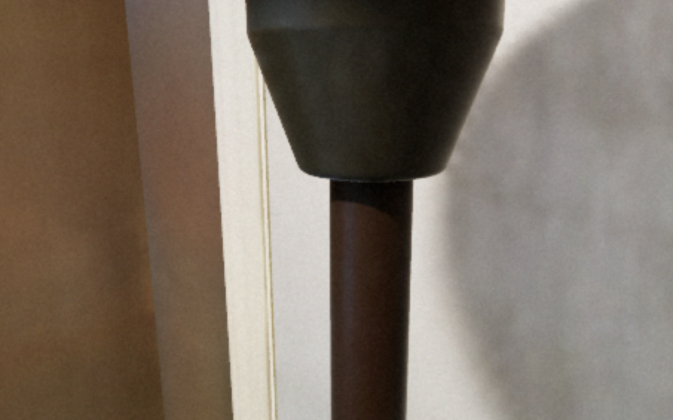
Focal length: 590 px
[request] Please tell me the depth of pixel (501, 244) as seen from the camera.
[reply] 387 mm
[request] In this image, which is closer: pixel (397, 212) or pixel (177, 275)?
[reply] pixel (397, 212)
[request] Check whether pixel (248, 184) lies at a greater depth than pixel (195, 333).
[reply] no
[request] Check: pixel (184, 141) nearer than 1000 mm to camera?
[reply] yes
[request] How far is pixel (428, 285) from me, looking through this camera?
[reply] 436 mm
[request] what's the real distance pixel (184, 141) to pixel (397, 212)
[reply] 546 mm
